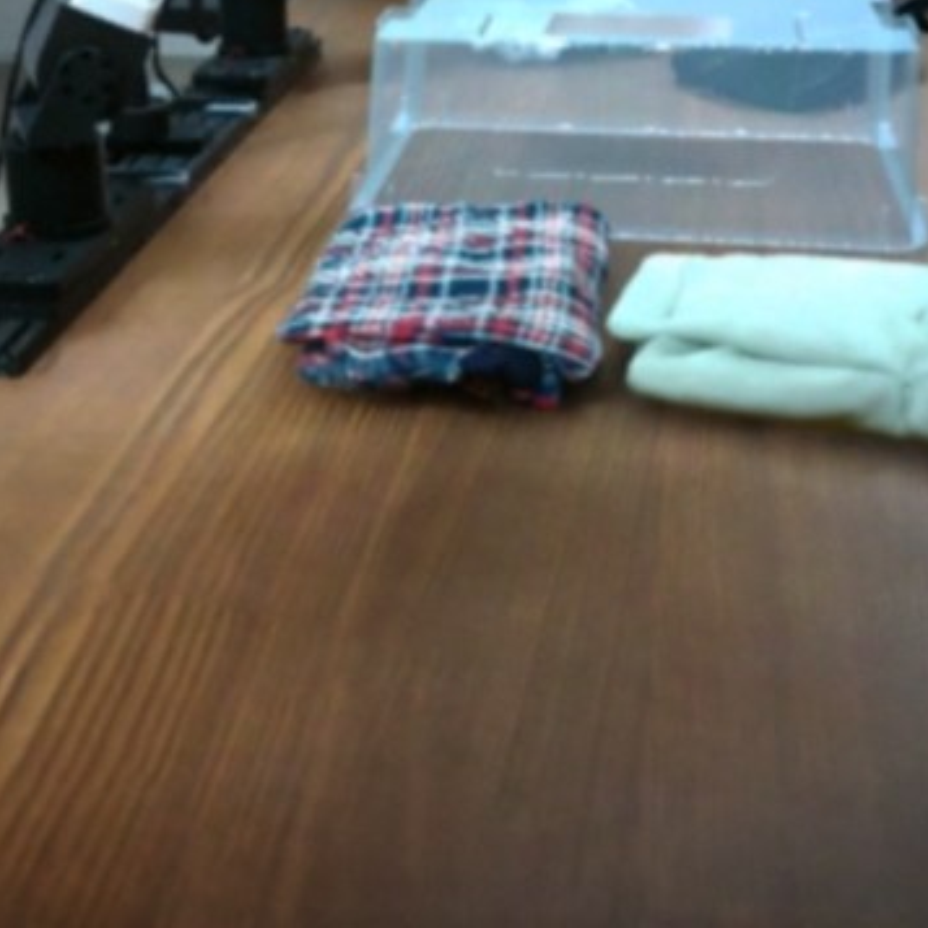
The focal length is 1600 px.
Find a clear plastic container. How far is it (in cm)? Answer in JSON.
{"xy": [487, 68], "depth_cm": 107.2}
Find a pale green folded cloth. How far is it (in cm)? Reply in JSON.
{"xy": [869, 349], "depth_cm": 80.5}
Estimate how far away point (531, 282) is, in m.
0.886
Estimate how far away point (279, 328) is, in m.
0.865
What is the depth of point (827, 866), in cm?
51.7
